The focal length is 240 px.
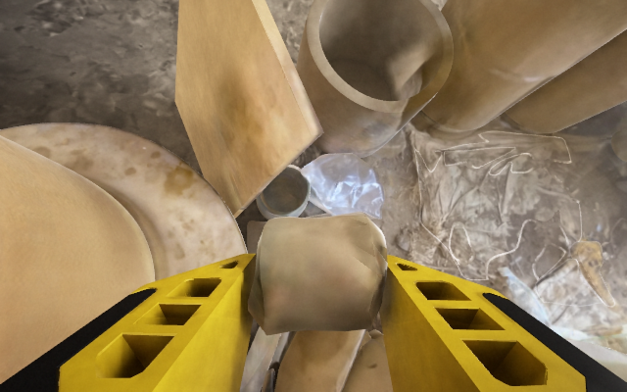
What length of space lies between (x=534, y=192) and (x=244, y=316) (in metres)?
0.855

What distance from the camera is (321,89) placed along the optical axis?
1.298 ft

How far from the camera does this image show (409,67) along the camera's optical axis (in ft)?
1.673

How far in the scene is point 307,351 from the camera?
422 mm

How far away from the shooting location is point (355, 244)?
0.078 metres

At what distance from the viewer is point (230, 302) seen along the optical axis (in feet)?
0.224

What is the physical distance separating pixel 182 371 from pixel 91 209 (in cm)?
22.1

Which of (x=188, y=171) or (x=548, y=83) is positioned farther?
(x=548, y=83)

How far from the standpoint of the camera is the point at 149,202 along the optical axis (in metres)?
0.311

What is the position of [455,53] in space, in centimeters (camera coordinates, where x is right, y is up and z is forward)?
(28.0, 28.2, 48.3)

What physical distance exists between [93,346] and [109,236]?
20.6cm

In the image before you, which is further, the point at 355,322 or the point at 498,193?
the point at 498,193

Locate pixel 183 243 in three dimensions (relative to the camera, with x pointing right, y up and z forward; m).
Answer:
(-0.164, -0.060, 0.308)

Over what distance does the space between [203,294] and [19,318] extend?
12.6 cm

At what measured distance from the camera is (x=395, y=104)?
0.393 meters

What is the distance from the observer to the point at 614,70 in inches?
18.59

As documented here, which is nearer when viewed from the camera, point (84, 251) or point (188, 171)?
point (84, 251)
